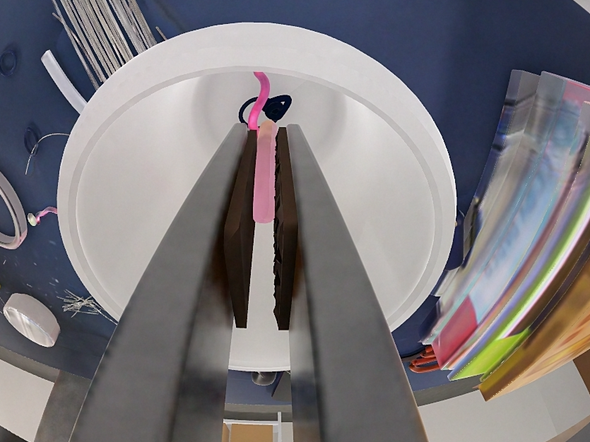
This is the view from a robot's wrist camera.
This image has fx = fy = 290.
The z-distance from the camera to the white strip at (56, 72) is 10.6 cm.
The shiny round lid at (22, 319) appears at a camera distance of 21.1 cm.
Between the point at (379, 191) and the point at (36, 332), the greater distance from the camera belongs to the point at (36, 332).
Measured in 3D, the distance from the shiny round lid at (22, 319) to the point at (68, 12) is 31.7 cm.
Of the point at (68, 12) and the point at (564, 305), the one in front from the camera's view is the point at (68, 12).
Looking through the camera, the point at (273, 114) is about 13.6 cm away.
